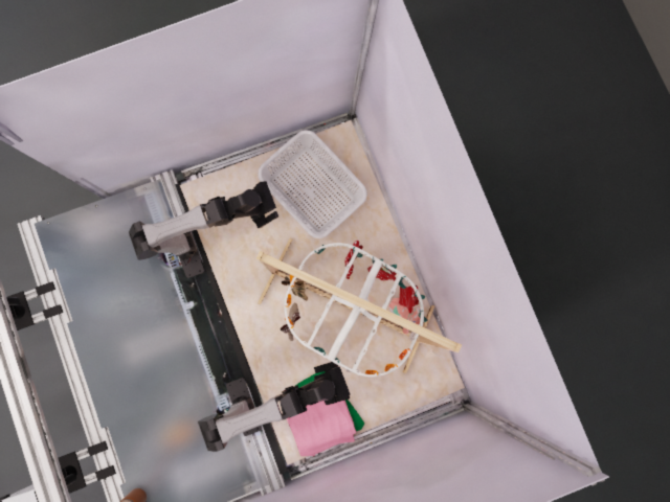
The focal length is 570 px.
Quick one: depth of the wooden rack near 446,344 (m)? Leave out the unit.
1.53
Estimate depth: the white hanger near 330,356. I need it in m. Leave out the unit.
1.62
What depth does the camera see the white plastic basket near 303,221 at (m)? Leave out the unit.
2.07
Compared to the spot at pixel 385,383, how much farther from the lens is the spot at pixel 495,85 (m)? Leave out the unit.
0.96
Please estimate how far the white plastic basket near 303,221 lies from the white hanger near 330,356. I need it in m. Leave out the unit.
0.62
